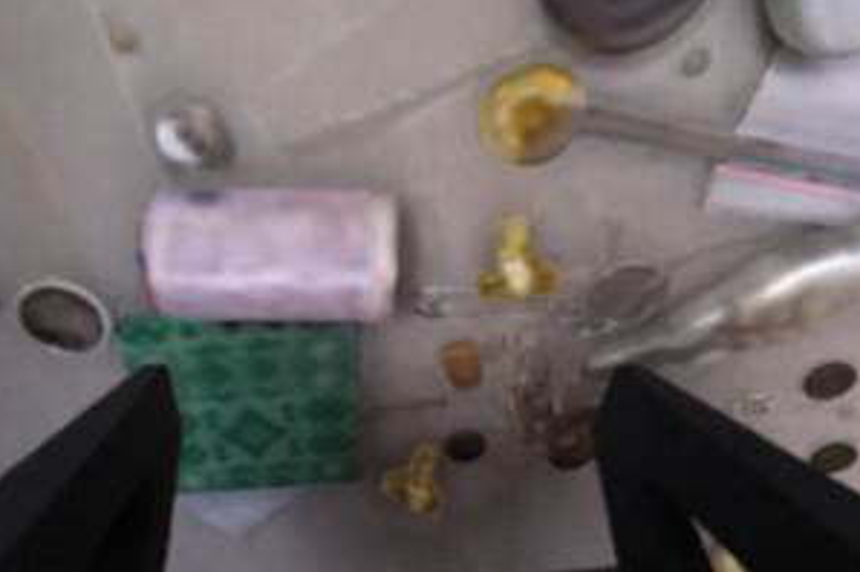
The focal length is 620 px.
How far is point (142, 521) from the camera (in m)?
0.075
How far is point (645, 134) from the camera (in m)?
0.117
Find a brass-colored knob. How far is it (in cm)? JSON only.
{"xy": [422, 498], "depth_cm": 17.4}
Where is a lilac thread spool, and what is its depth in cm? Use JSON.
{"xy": [229, 278], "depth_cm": 11.4}
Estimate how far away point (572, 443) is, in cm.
17.1
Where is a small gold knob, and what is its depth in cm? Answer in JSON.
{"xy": [535, 96], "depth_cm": 11.4}
